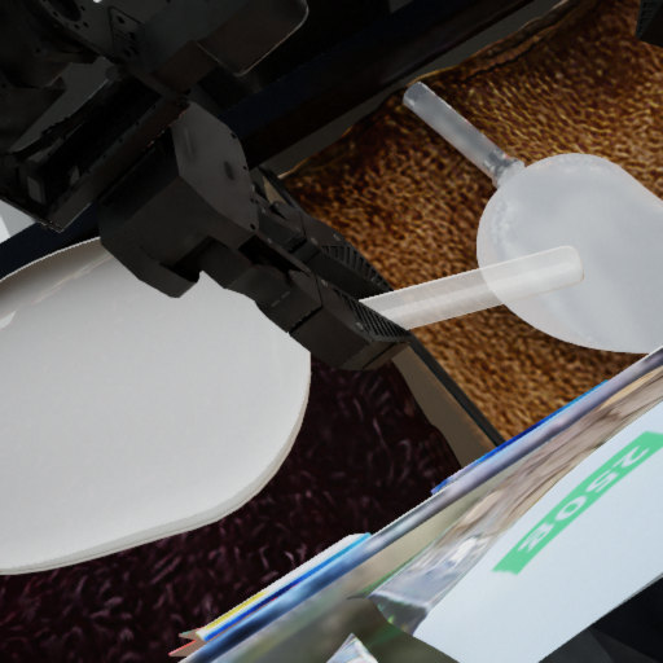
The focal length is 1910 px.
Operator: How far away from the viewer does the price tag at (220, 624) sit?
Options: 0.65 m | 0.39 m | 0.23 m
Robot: 0.65 m
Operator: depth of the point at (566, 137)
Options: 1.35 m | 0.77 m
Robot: 1.35 m
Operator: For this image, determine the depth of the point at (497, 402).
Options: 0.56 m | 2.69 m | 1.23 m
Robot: 1.23 m
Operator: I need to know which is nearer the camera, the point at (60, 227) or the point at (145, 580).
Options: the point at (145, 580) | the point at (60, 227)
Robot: the point at (60, 227)
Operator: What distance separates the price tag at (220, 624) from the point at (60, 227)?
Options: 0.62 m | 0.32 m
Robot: 0.32 m
